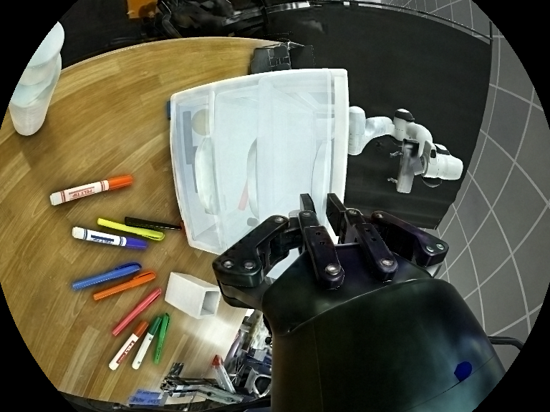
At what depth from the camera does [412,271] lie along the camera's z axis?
2.92 inches

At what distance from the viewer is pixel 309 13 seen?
73.3cm

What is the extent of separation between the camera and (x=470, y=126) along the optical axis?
770 millimetres

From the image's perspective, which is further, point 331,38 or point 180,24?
point 331,38

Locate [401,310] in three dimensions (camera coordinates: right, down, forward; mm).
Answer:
(28, 23, 33)

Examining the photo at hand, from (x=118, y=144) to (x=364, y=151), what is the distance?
1368 millimetres

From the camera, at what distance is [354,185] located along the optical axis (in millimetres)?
1450

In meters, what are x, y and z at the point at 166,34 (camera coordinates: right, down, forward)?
(-0.522, -0.825, 0.583)

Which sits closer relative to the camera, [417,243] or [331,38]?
[417,243]

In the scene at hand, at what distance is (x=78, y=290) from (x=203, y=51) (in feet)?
1.707

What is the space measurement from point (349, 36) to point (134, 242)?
131.8 cm

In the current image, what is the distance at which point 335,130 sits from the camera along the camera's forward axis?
19.0cm

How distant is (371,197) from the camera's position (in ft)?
4.916

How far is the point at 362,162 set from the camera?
130.2 centimetres

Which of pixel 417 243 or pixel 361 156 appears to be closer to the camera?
pixel 417 243

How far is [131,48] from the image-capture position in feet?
0.598

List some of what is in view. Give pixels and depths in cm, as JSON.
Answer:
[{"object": "blue marker", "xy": [89, 280], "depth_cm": 17.9}, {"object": "red capped white marker", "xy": [131, 339], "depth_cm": 23.3}, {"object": "yellow marker", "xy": [102, 221], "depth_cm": 20.4}, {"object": "orange capped white marker", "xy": [66, 194], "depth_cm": 14.4}, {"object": "white square pen holder", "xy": [200, 301], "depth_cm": 31.3}]

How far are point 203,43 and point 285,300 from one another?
51.3 centimetres
